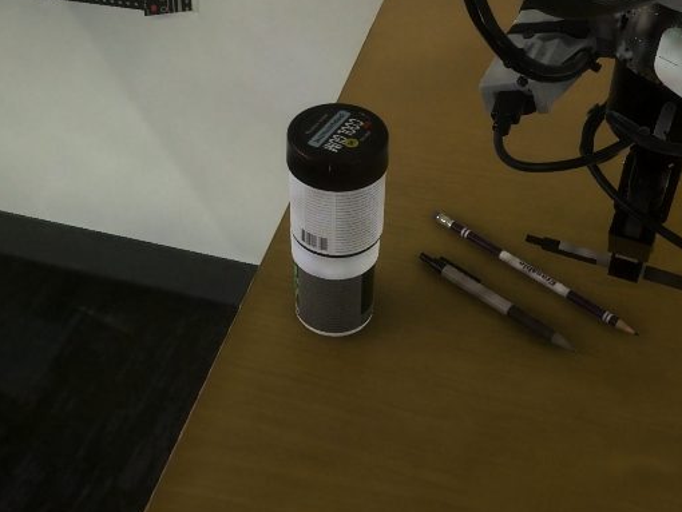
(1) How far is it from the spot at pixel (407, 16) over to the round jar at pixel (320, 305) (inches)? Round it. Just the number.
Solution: 18
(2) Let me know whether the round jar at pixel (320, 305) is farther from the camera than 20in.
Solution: Yes
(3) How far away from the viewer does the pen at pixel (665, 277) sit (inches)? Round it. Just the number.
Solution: 28
